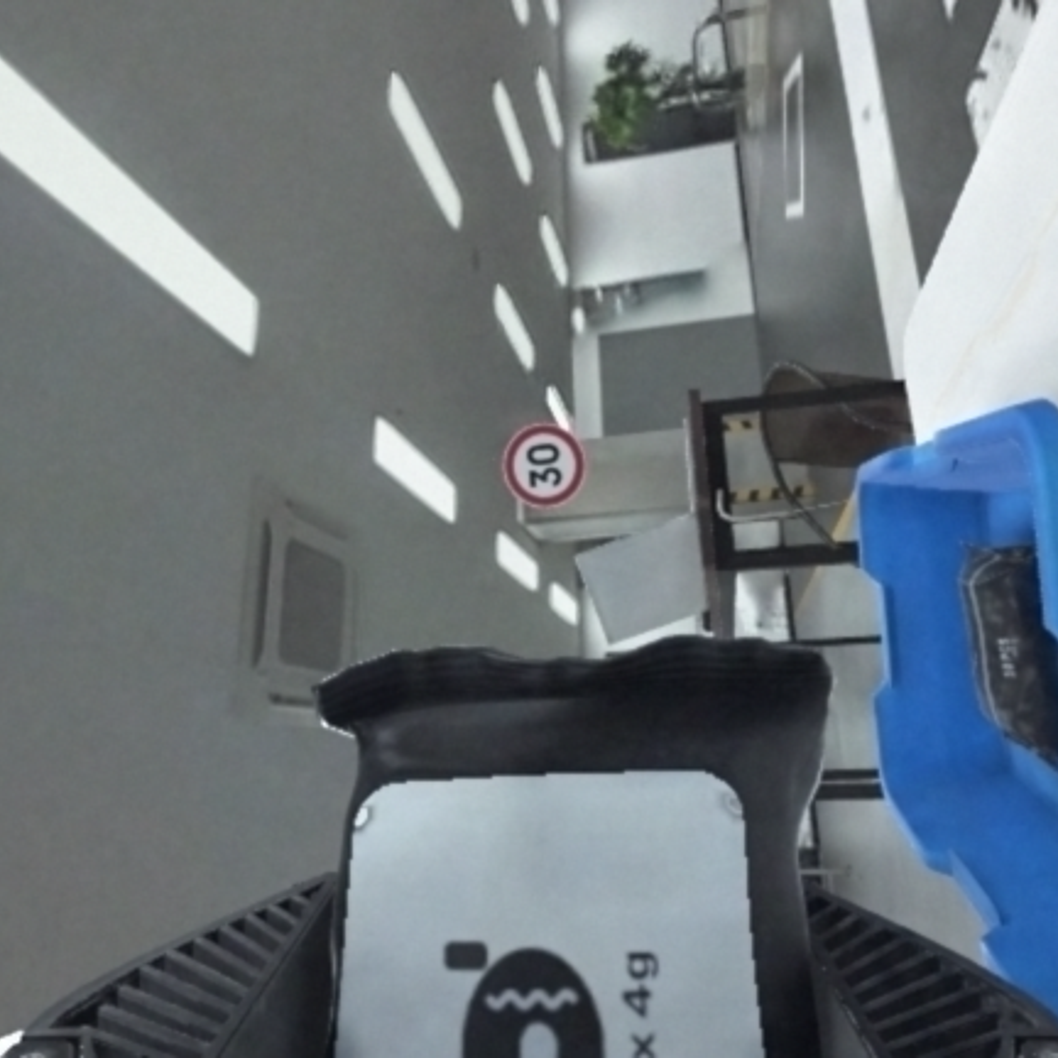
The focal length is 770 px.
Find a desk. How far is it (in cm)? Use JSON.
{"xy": [723, 584], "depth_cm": 146.2}
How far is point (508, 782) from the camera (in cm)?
10.5
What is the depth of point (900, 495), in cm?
52.7
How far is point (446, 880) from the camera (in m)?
0.103
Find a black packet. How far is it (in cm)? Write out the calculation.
Location: (1002, 652)
Edge pixels: (1001, 546), (1035, 754)
Size in pixels = √((1035 − 1001)² + (754 − 546)²) = 211 px
Real size ≈ 11.8 cm
Distance from the camera = focal length × real size / size in pixels = 770 × 11.8 / 211 = 43.1 cm
